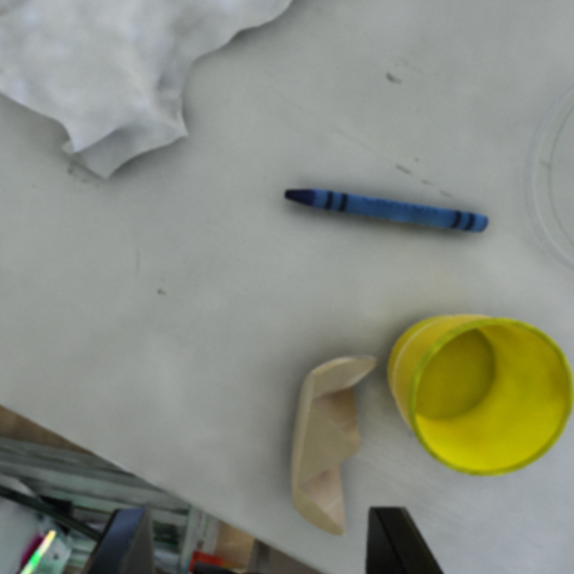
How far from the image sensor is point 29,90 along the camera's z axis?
9.0cm

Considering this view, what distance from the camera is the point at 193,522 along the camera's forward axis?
0.35m

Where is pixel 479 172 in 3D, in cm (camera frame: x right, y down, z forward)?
(8.1, -5.0, 14.6)

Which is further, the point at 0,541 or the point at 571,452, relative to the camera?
the point at 0,541

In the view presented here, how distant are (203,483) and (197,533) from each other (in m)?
0.28

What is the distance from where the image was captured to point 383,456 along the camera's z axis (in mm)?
156

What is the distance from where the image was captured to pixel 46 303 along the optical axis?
13.0 centimetres

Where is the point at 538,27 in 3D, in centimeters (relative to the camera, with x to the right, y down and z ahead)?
(10.2, -10.7, 14.2)

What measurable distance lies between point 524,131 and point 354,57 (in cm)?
7.9

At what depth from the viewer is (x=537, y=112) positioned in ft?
0.48

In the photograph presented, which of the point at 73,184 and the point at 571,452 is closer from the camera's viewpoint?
the point at 73,184

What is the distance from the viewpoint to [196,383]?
14.2 centimetres

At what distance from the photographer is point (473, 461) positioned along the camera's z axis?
0.13 metres

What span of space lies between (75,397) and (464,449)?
16.9 centimetres

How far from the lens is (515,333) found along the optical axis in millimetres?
131

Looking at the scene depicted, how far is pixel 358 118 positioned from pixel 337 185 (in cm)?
2.9
